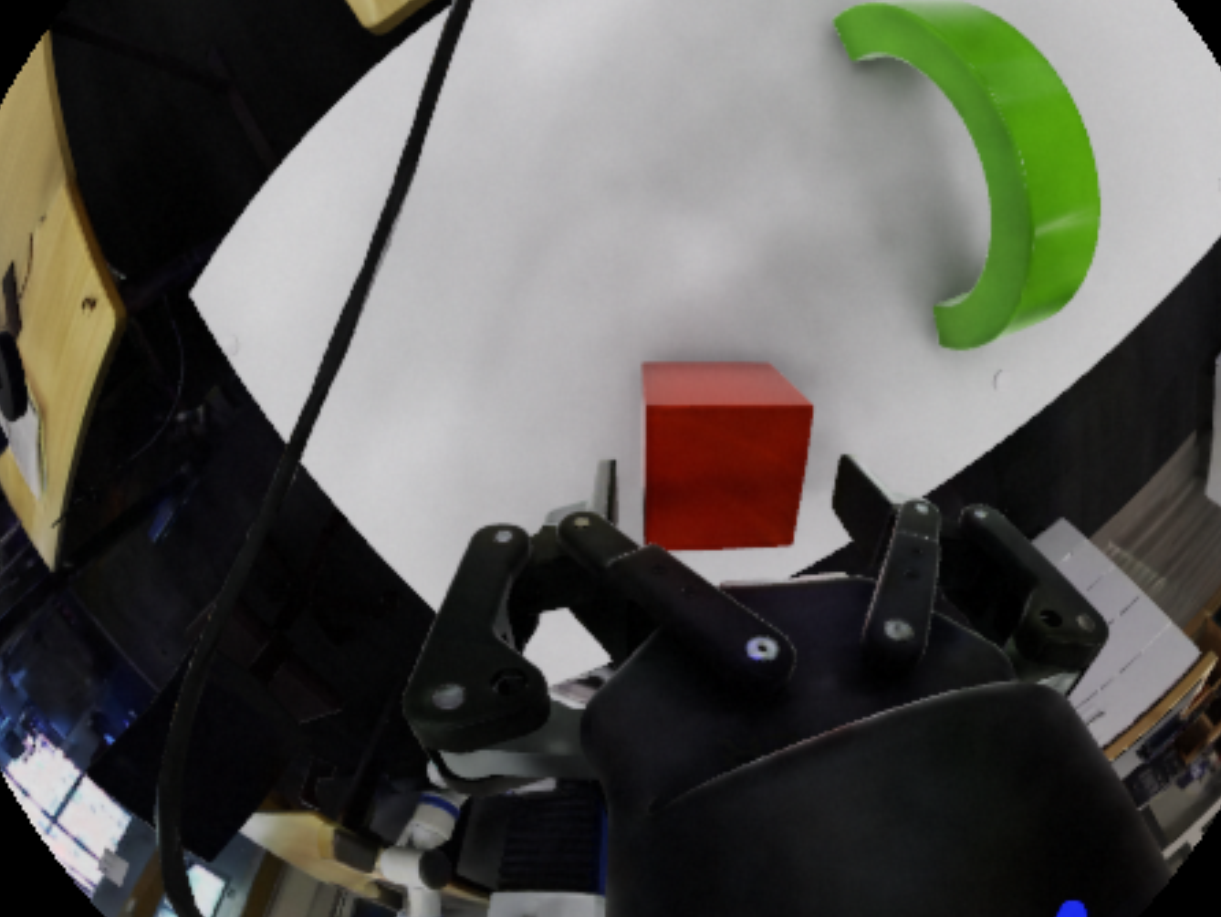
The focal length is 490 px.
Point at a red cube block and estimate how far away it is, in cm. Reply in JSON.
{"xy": [737, 414], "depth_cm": 13.7}
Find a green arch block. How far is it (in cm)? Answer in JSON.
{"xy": [1041, 162], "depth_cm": 8.3}
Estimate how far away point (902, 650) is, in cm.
6.6
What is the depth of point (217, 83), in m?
0.713
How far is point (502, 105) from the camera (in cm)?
14.7
